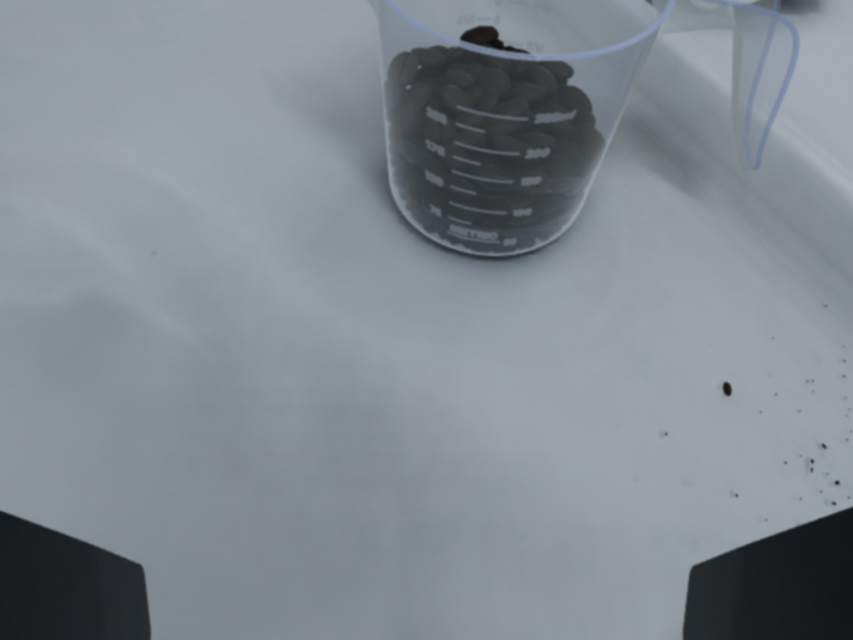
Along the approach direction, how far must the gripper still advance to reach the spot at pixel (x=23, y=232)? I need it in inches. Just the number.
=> 6.7
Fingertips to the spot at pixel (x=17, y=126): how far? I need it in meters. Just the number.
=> 0.258
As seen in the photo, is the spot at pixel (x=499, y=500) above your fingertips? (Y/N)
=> Y.
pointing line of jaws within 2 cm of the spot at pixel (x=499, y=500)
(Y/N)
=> N.
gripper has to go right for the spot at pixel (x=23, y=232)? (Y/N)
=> N.
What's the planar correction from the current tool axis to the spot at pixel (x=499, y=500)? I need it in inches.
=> right by 0.9, down by 1.8
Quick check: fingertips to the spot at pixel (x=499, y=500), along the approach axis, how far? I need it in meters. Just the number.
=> 0.102
